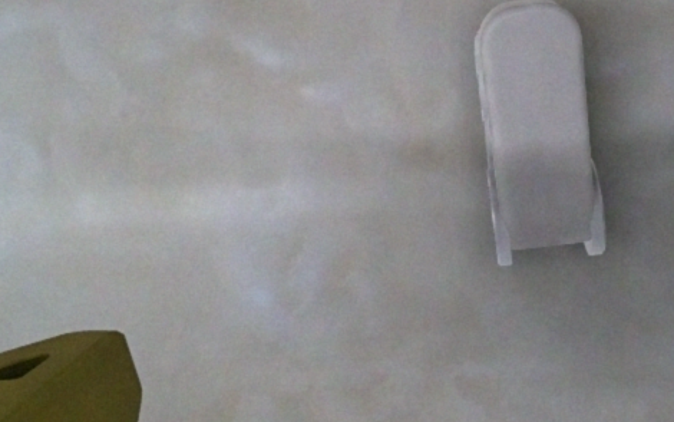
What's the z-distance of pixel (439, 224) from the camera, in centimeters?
21.1 centimeters.
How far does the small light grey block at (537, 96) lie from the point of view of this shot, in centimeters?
16.4 centimeters.
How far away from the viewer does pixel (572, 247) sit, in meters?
0.204 meters.
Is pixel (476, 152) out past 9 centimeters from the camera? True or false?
True.
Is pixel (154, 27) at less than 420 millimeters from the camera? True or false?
True.
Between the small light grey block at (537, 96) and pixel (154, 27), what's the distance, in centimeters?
11.5 centimeters.
